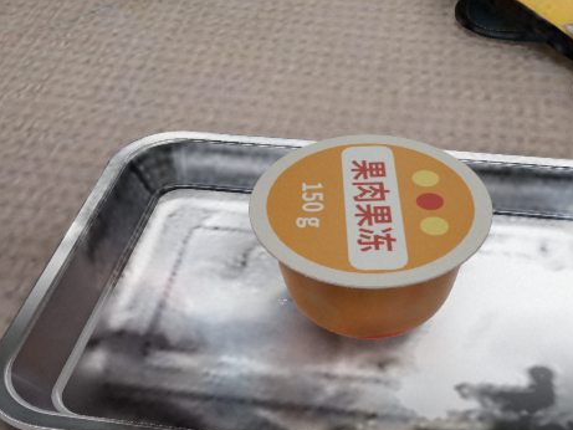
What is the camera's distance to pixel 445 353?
366 millimetres

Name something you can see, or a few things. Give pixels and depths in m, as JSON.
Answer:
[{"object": "jelly cup", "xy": [349, 203], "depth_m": 0.356}]

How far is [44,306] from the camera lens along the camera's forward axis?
368 mm

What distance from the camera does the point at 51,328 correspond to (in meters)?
0.367

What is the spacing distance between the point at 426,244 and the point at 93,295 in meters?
0.139

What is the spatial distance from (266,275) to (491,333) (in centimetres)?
9.4

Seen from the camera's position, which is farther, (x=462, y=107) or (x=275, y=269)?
(x=462, y=107)

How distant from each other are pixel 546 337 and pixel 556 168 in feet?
0.286

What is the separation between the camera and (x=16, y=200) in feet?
1.473

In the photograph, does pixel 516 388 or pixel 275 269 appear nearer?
pixel 516 388

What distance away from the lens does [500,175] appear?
0.427 metres

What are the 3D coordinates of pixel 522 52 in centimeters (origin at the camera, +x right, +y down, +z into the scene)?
(13.2, -9.1, 53.7)

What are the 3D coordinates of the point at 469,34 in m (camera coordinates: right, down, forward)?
(0.106, -0.104, 0.556)

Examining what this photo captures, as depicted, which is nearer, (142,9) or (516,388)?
(516,388)

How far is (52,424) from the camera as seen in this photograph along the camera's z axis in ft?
1.062

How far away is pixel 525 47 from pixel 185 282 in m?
0.256

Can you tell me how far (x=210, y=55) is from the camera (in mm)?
547

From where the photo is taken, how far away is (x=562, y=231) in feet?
1.367
